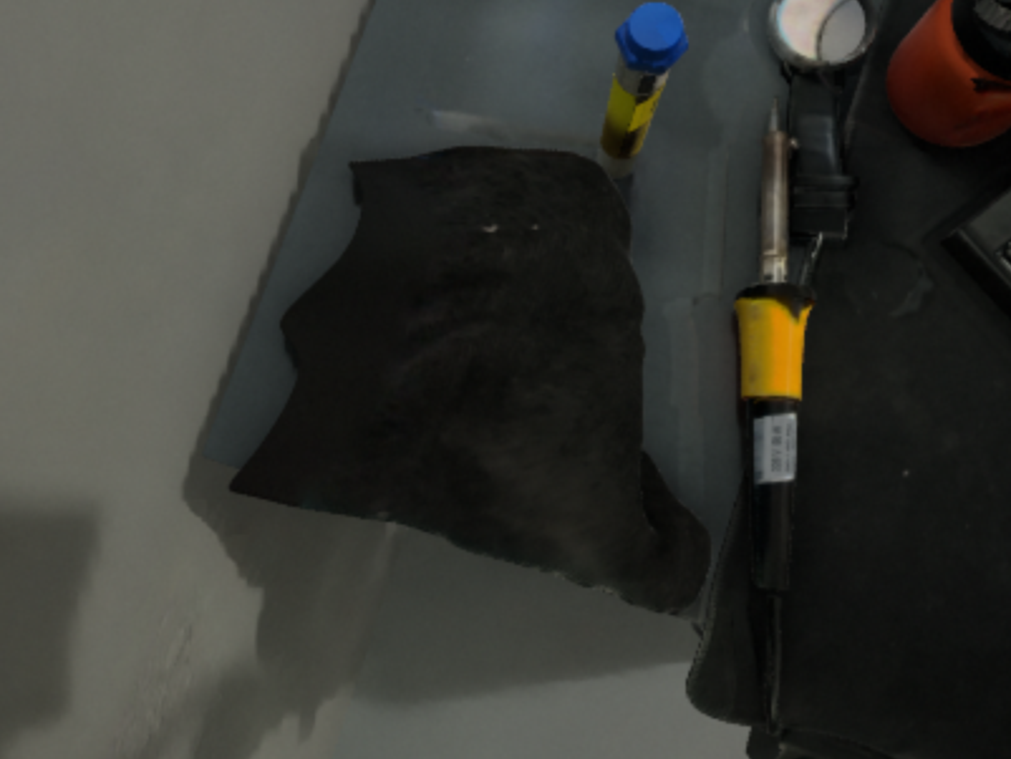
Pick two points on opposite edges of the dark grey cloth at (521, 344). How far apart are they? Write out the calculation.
Real size ≈ 17.1 cm
Edge pixels: (463, 549), (575, 154)
Size in the image = √((575 - 463)² + (549 - 154)²) = 411 px
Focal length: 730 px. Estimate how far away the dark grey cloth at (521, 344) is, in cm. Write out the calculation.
Depth = focal length · real size / size in the image = 730 · 17.1 / 411 = 30.4 cm
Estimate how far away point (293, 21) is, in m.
0.300
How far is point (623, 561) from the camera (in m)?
0.277
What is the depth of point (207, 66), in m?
0.251
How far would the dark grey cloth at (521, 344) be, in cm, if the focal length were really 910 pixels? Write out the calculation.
Depth = focal length · real size / size in the image = 910 · 17.1 / 411 = 37.9 cm
